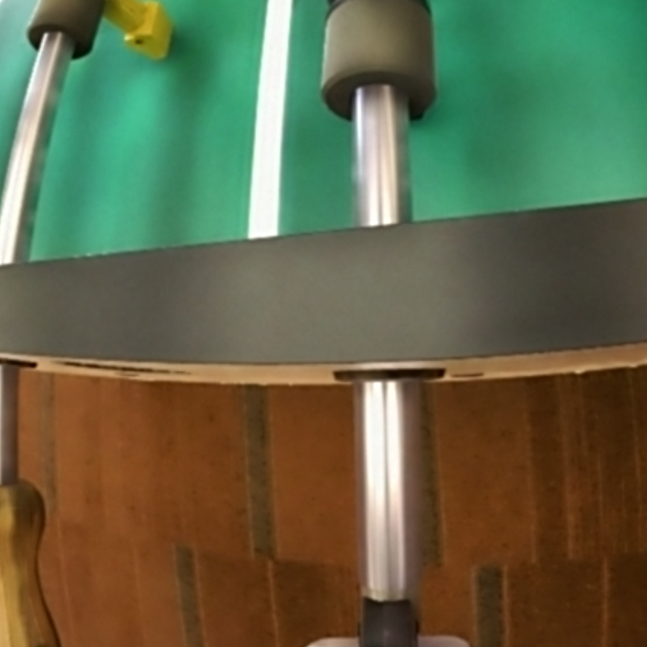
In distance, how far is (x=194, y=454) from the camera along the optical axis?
1.100 m

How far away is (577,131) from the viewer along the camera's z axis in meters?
0.191

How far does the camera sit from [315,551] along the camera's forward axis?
98.2 cm

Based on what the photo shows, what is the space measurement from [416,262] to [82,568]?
1402mm

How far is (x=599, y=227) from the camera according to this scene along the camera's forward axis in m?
0.085

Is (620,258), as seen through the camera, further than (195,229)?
No

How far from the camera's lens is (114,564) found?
1.149 meters

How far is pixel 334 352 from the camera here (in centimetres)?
10.1

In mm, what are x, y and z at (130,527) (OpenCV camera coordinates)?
(-441, 475, 1142)

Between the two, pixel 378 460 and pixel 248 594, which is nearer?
pixel 378 460

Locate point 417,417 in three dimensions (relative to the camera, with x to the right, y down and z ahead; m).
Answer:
(0.022, 0.023, 0.127)

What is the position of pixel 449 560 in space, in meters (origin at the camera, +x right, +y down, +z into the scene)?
(0.210, 0.429, 0.892)

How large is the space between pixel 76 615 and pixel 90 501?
33.9 cm

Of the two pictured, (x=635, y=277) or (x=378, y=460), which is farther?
(x=378, y=460)

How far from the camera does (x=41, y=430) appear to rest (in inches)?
50.25

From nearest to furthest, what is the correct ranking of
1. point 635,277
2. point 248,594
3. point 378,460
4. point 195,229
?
point 635,277, point 378,460, point 195,229, point 248,594

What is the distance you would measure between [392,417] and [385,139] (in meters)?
0.069

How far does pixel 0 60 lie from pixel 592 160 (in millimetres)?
432

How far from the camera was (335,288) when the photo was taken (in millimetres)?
102

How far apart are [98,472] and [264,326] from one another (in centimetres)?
125.6

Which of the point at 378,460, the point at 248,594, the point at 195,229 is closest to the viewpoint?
the point at 378,460

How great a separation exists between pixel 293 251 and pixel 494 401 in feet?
2.817

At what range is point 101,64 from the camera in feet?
0.978
